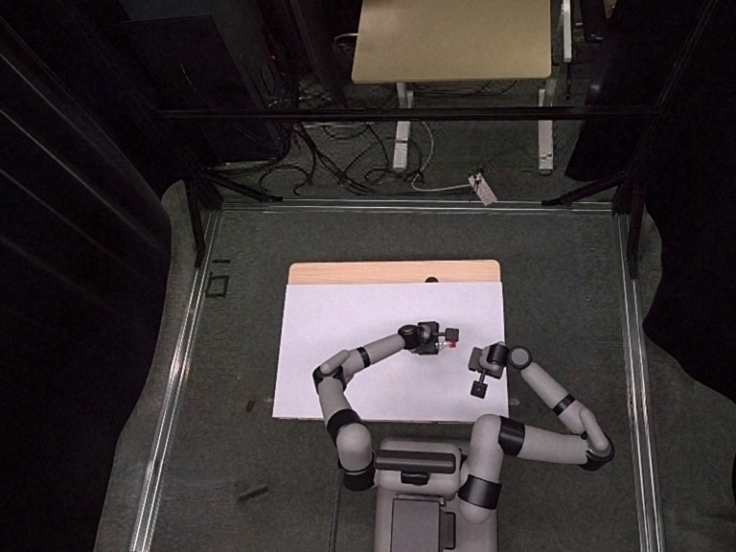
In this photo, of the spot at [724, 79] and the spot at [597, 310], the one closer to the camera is the spot at [724, 79].
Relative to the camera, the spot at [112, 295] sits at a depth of 2.5 meters.
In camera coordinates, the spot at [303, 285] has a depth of 2.2 meters.
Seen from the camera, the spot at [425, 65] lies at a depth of 2.4 meters.
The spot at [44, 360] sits 2.2 meters from the camera.
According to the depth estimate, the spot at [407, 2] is 2.6 meters from the camera.
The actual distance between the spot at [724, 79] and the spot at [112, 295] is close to 2.5 meters.
